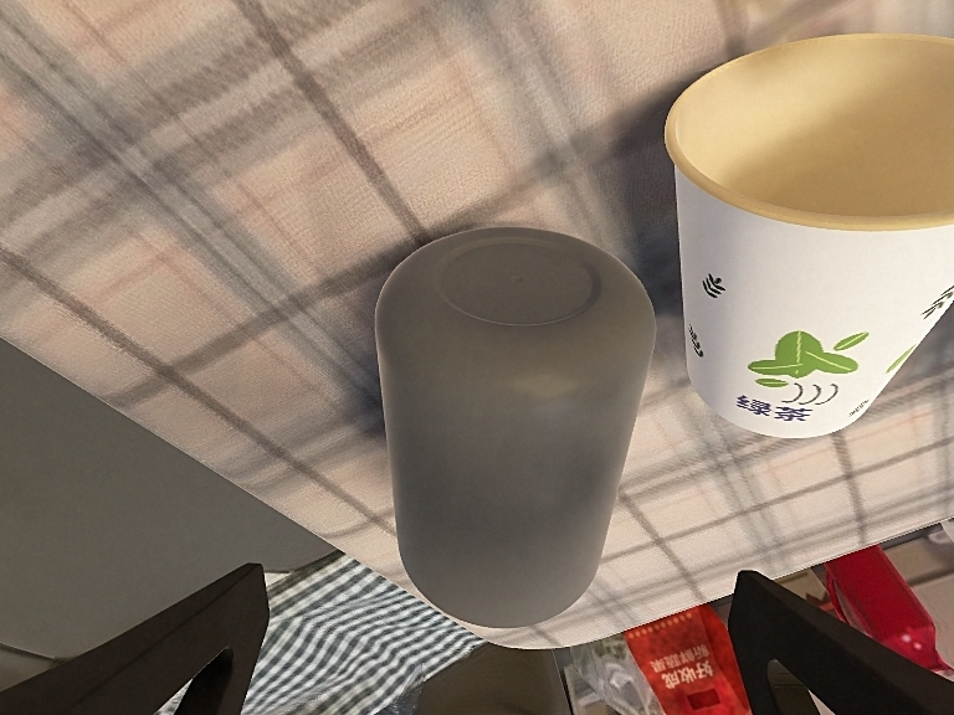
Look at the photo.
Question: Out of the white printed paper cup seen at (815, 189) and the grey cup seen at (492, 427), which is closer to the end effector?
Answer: The grey cup.

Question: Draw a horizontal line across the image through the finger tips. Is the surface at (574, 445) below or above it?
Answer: The surface at (574, 445) appears above the finger tips in the image.

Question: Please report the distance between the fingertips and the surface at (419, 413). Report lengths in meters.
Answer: 0.040 m from the fingertips.

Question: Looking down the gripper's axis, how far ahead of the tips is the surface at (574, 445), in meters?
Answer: 0.024 m along the approach axis.

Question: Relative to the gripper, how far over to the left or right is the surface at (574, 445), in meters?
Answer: My estimate is 0.017 m to the right.

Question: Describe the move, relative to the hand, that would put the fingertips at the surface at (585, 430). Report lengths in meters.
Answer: Move 0.019 m to the right, 0.023 m up and 0.024 m forward.

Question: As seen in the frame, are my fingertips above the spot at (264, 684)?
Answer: Yes.

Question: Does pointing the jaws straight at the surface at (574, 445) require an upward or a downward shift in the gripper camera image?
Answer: Go up.

